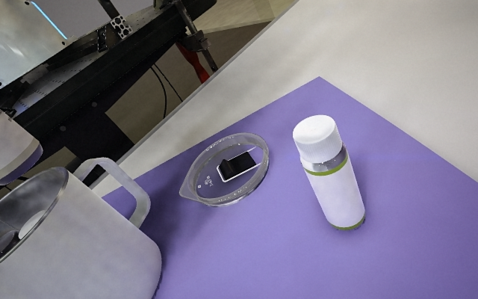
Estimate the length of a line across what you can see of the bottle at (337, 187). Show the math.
Physical size: about 2.3 cm
Opposite edges: (316, 196), (356, 181)
Size in the image = sqrt((356 - 316)^2 + (196 - 181)^2) = 43 px
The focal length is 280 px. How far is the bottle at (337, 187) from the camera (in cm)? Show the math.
Distance from the camera = focal length * physical size / size in the image = 280 * 2.3 / 43 = 15.0 cm
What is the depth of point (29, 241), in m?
0.142
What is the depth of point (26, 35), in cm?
45.1
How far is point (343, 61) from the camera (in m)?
0.321
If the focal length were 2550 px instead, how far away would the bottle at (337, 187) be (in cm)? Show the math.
Distance from the camera = focal length * physical size / size in the image = 2550 * 2.3 / 43 = 136.4 cm
